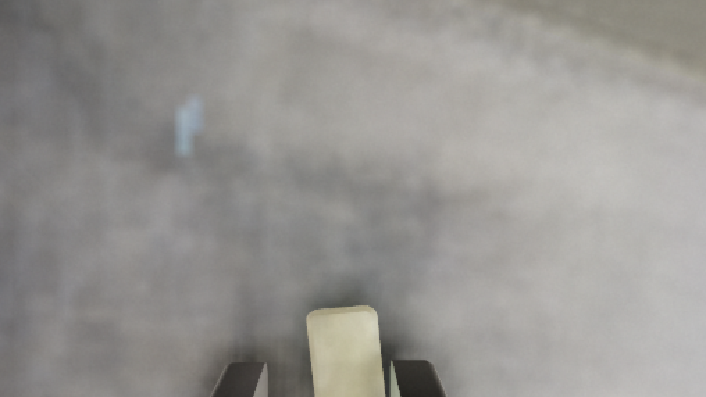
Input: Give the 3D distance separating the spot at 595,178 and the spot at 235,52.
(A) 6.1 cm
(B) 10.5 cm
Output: A
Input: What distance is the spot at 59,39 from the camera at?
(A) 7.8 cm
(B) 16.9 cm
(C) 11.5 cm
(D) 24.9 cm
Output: A
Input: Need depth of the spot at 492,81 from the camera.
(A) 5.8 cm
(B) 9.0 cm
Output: B
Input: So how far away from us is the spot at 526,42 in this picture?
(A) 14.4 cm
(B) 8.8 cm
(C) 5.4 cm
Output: B
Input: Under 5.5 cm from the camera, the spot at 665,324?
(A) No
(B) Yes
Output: A
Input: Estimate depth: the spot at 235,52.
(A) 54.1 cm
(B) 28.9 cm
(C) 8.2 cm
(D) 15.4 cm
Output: C
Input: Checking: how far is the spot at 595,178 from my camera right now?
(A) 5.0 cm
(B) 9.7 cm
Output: B
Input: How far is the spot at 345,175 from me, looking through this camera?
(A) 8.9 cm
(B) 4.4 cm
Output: A
